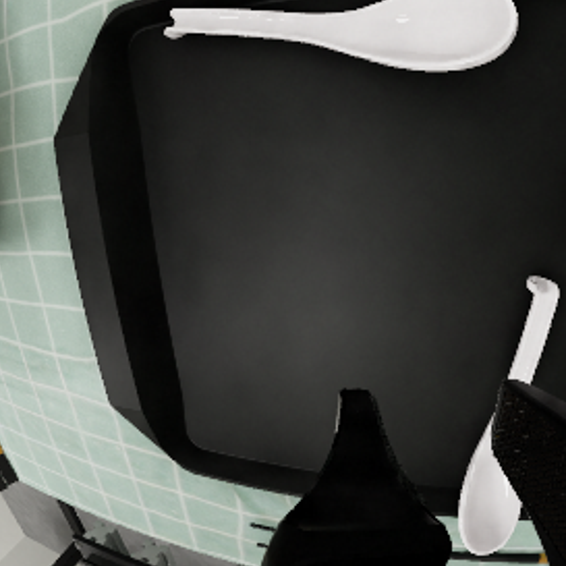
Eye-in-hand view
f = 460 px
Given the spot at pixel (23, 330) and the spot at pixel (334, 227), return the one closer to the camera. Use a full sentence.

Checking the spot at pixel (23, 330) against the spot at pixel (334, 227), the one with less depth is the spot at pixel (334, 227).

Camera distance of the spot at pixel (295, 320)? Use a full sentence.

The spot at pixel (295, 320) lies at roughly 237 mm from the camera.

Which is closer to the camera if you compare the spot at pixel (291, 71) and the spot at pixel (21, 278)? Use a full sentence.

From the camera's viewpoint, the closer of the spot at pixel (291, 71) and the spot at pixel (21, 278) is the spot at pixel (291, 71).

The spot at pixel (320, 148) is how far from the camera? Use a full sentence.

Seen from the camera, the spot at pixel (320, 148) lies at a depth of 201 mm.

